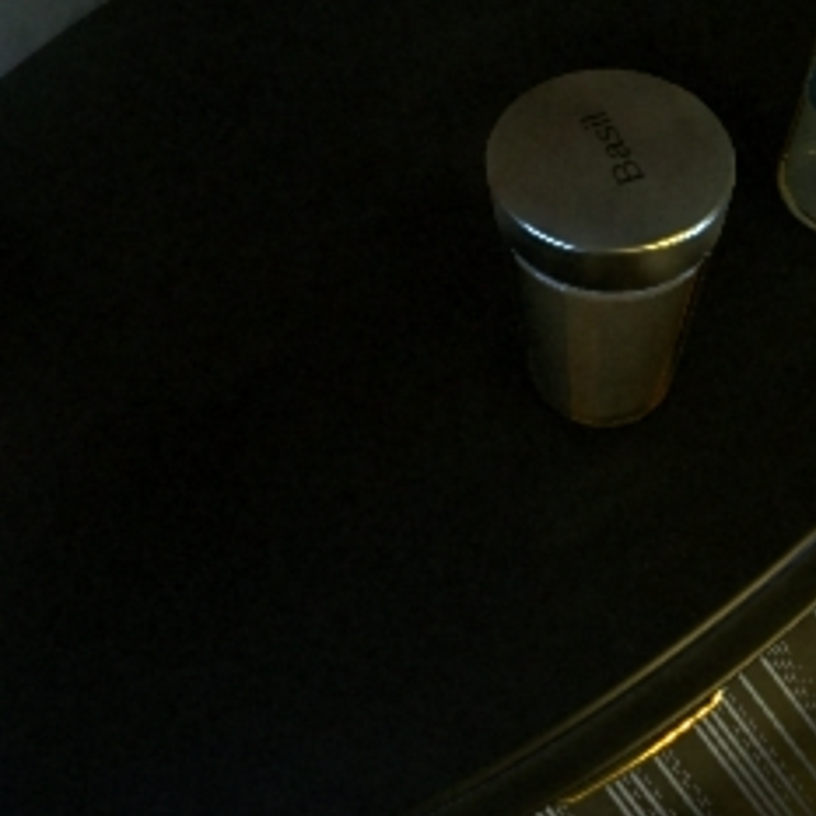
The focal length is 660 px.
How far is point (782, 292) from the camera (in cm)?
19.3
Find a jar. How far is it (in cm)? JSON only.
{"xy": [621, 351], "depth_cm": 13.3}
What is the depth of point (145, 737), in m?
0.156
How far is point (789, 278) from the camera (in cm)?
19.5
